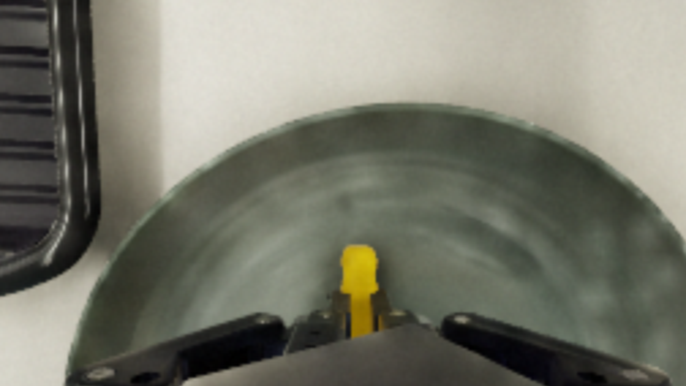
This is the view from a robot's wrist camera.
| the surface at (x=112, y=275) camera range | 16cm |
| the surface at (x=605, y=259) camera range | 18cm |
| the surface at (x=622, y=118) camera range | 19cm |
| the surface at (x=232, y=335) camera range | 12cm |
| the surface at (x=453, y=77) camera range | 19cm |
